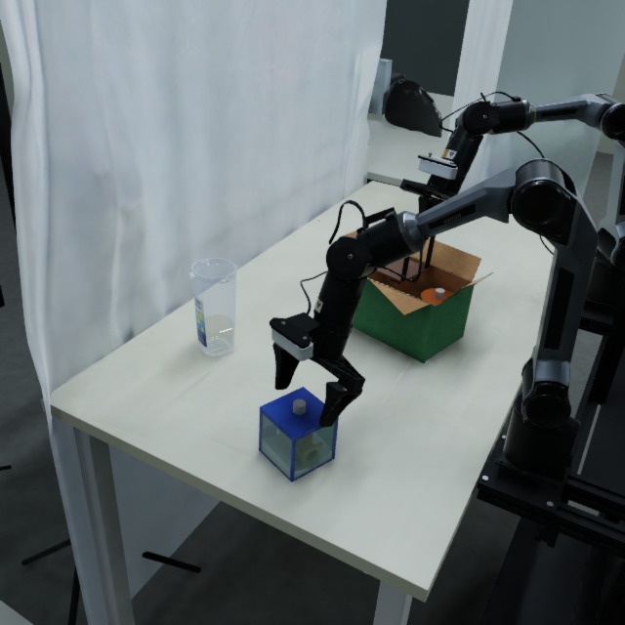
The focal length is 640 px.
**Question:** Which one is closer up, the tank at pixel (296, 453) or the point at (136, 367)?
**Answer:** The tank at pixel (296, 453).

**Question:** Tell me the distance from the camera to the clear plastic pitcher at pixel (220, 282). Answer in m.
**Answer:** 1.112m.

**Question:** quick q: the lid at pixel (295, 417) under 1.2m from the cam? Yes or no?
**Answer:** Yes.

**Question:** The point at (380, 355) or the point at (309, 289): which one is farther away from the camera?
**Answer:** The point at (309, 289).

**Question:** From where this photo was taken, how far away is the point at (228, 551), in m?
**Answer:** 1.721m.

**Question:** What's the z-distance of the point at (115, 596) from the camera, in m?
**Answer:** 1.326m.

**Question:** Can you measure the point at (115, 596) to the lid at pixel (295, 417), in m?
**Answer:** 0.704m.

